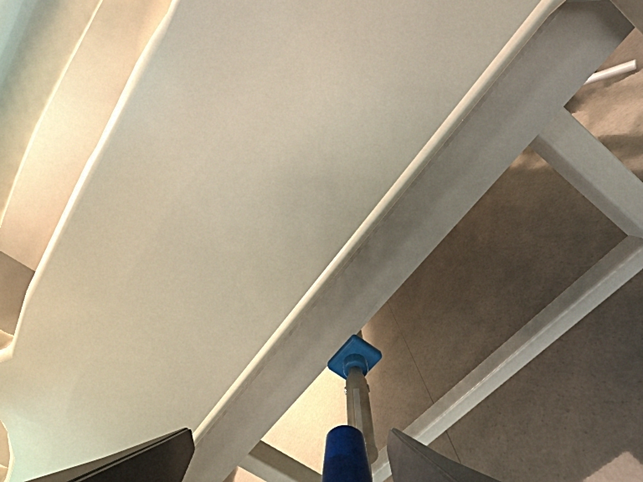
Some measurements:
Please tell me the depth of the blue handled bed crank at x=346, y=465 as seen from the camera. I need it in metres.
0.111 metres.
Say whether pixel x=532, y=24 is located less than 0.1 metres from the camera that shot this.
No.
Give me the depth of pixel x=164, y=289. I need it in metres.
0.242 metres.
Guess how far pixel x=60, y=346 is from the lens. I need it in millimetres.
266 millimetres.
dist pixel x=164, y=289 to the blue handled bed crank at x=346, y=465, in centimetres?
20.3 centimetres.
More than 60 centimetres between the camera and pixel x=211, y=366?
No.
